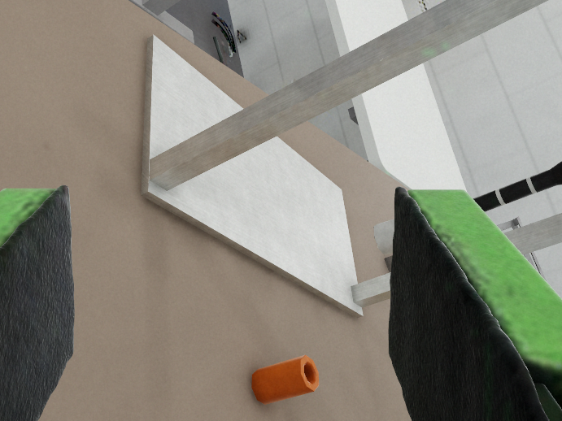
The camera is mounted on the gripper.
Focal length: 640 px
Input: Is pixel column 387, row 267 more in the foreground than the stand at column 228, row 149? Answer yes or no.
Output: No.
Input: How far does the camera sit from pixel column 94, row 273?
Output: 41.7 cm.
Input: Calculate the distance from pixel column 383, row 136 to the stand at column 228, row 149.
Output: 86.0 cm.
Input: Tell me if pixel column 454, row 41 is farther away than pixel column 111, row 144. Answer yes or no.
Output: No.
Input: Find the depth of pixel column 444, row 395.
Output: 6.1 cm.
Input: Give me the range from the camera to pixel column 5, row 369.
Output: 6.3 cm.
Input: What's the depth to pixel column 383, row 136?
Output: 128.2 cm.
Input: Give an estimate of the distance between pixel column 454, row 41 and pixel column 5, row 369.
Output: 37.3 cm.
